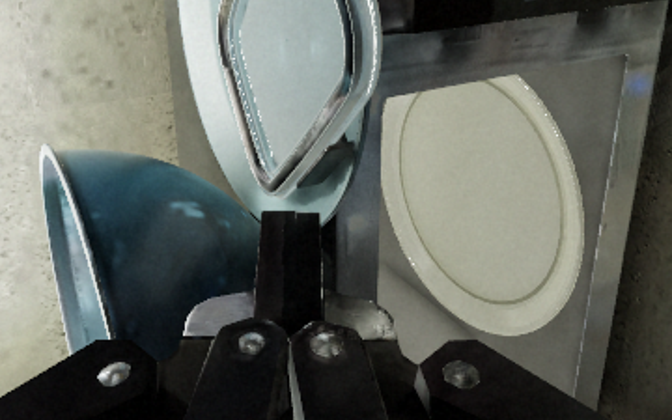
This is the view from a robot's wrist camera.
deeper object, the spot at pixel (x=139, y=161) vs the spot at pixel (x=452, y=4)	The spot at pixel (x=139, y=161)
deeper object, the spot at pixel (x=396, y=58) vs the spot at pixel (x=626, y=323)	The spot at pixel (x=626, y=323)
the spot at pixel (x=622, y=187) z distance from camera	482 millimetres
